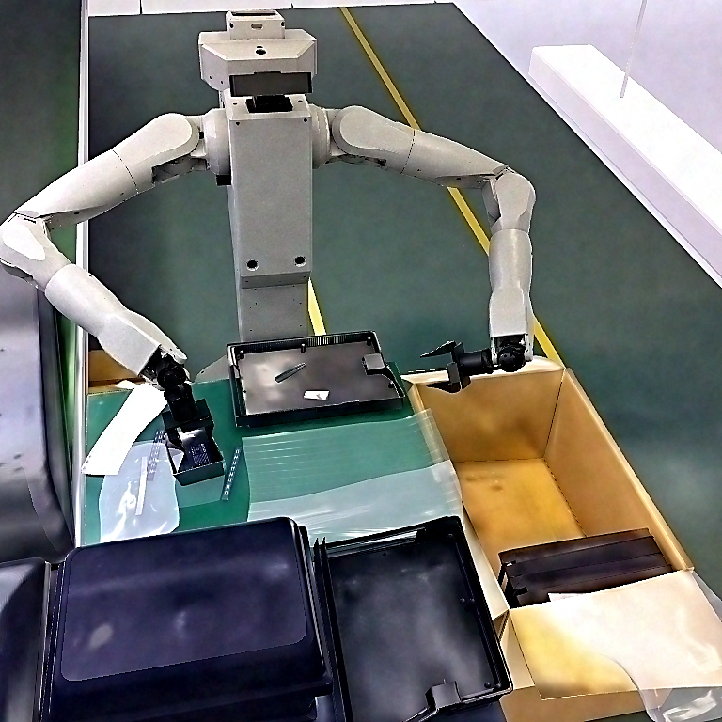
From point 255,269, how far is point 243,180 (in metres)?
0.24

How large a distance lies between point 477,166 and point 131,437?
1.06 meters

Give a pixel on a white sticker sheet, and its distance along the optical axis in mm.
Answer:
(114,454), 1941 mm

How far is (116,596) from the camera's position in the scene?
1.49 meters

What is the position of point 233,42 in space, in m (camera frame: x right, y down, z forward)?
(-0.296, -0.739, 1.938)

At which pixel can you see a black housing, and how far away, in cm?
(361, 384), 219.8 cm

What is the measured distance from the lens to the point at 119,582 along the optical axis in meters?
1.51

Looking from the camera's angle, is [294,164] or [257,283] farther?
[257,283]

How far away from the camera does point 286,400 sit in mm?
2139

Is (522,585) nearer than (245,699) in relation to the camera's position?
No

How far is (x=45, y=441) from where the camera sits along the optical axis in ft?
5.94

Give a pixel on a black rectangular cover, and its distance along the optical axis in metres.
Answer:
[219, 651], 1.410 metres

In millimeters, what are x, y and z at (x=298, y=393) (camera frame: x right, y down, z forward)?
(-162, 84, 2163)

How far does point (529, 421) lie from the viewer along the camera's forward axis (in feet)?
8.22

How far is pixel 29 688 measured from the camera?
4.718 feet

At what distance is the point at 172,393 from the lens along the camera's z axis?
72.37 inches

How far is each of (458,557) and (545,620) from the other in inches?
9.97

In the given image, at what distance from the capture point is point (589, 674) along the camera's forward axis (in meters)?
1.71

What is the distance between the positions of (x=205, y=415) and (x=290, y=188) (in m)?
0.57

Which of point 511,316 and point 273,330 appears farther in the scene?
point 273,330
